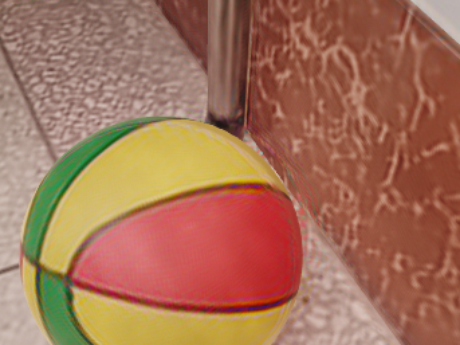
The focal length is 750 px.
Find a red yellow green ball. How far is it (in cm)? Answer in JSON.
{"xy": [149, 235], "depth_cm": 45.4}
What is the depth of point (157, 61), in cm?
87.0
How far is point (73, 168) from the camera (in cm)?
49.3
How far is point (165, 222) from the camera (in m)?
0.456
